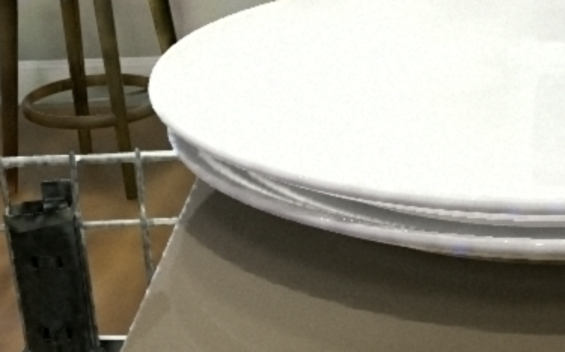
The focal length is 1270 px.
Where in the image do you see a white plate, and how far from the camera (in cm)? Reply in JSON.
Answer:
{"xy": [478, 103], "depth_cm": 34.7}

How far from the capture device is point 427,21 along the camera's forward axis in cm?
41.6

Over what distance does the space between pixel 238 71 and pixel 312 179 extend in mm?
107

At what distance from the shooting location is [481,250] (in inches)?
10.02

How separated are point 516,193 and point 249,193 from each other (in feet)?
0.20

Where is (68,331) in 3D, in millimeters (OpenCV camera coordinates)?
(-142, 103, 829)

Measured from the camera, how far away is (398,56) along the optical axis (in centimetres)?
39.1

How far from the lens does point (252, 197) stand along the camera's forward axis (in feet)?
0.93

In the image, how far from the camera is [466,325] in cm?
26.4

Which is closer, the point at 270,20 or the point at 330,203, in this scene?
the point at 330,203

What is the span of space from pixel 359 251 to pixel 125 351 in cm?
6.8

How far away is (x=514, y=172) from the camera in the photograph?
0.30 m

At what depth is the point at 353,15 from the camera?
0.41 meters

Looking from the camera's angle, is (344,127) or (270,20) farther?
(270,20)

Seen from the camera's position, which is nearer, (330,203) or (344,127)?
(330,203)

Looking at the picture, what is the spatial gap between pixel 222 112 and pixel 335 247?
53mm

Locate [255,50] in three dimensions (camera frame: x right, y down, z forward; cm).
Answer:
(-0.8, -3.8, 38.3)

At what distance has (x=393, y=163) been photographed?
30.7 cm
